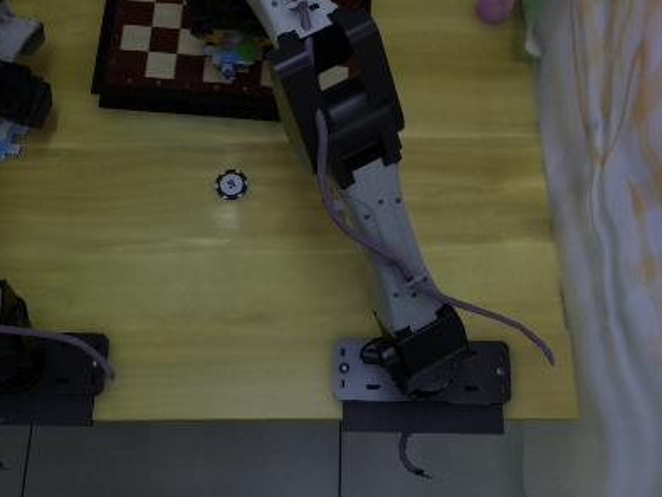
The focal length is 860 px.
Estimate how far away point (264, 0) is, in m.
0.72
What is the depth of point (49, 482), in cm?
163.3
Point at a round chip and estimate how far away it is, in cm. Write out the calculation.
Position in the image: (237, 187)
Endpoints: (215, 184), (248, 184)
Size in pixels = 248 - 215 = 33 px
Physical size: about 4.1 cm
Depth = focal length * physical size / size in pixels = 860 * 4.1 / 33 = 106.8 cm
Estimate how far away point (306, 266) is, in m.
1.03
